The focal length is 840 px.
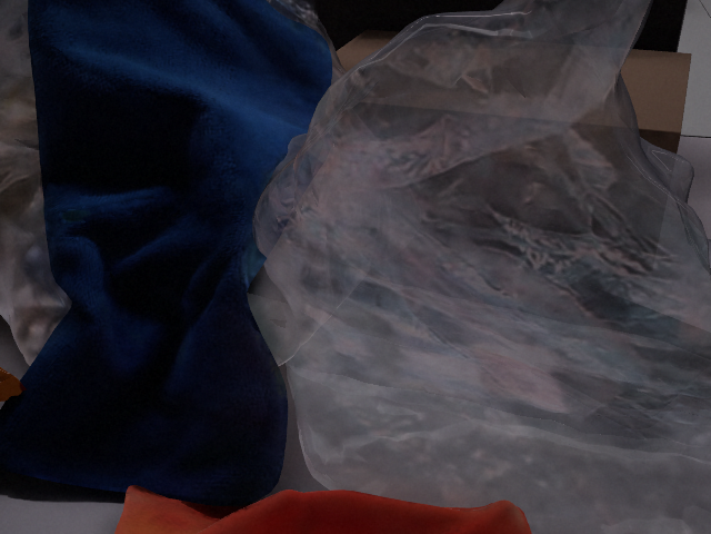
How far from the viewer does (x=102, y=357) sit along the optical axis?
1.224 ft

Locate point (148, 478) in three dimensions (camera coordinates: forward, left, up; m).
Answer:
(0.356, 0.088, -0.090)

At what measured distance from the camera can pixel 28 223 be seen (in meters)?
0.424

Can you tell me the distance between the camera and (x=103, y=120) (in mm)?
403

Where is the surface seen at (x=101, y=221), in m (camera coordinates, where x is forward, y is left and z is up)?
(0.387, 0.117, 0.021)

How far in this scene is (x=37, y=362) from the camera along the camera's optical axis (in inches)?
14.80

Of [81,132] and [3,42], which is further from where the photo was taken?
[3,42]

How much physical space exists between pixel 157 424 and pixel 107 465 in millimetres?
28

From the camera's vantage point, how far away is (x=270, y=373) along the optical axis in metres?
0.354

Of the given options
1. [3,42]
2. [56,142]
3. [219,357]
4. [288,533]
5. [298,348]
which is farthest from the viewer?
[3,42]

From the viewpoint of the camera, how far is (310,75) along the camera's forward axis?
484mm

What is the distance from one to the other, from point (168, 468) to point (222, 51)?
0.669 ft

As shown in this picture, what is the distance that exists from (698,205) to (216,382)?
0.391m

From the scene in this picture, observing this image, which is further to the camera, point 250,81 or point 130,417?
point 250,81

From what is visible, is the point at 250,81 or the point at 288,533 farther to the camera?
the point at 250,81

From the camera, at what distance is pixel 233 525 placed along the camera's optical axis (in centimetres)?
30.3

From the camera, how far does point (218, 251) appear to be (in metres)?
0.370

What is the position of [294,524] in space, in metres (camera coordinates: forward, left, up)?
(0.308, 0.022, -0.094)

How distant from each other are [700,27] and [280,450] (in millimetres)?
852

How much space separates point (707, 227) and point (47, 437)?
1.428 ft

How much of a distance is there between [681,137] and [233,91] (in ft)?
1.475

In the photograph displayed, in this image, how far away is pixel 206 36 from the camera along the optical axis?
0.419 m

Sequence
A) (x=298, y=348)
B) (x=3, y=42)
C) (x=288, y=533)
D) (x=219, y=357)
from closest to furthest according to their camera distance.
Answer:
(x=288, y=533) → (x=219, y=357) → (x=298, y=348) → (x=3, y=42)
